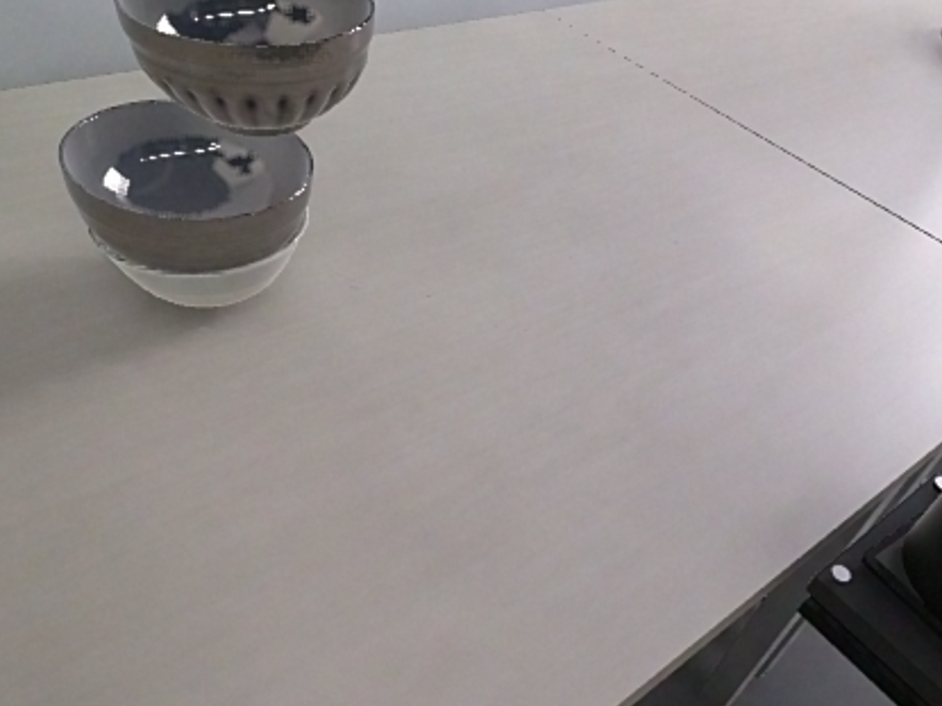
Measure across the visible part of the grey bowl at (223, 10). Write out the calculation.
Actual size ≈ 12.6 cm
Opposite edges: (129, 45), (369, 45)
Size in the image = 369 − 129 = 240 px
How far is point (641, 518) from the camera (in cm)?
44.2
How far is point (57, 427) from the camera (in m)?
0.430
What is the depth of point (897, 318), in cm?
62.2
